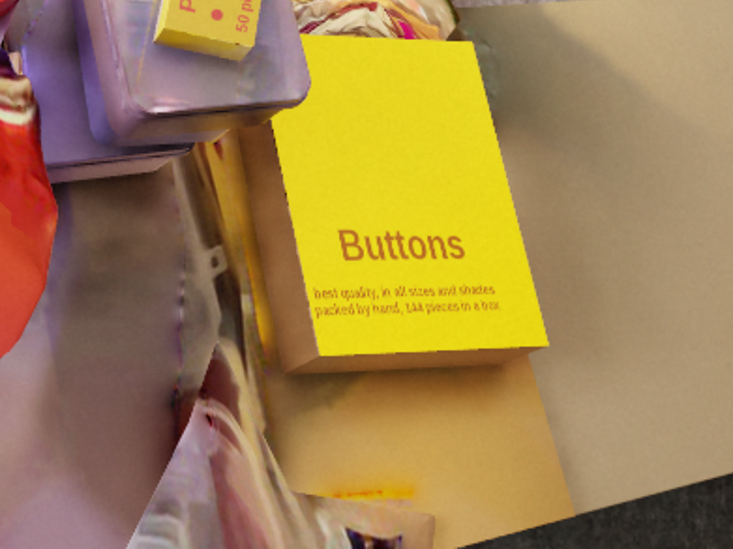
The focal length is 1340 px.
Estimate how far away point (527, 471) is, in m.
1.130
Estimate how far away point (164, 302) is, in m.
1.063
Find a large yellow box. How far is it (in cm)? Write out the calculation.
Position in the image: (330, 208)
Edge pixels: (354, 37), (417, 367)
Span in pixels = √((417 − 354)² + (367 − 37)²) = 336 px
Real span ≈ 27.9 cm
Depth = focal length × real span / span in pixels = 1340 × 27.9 / 336 = 111.3 cm
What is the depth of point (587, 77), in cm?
133.2
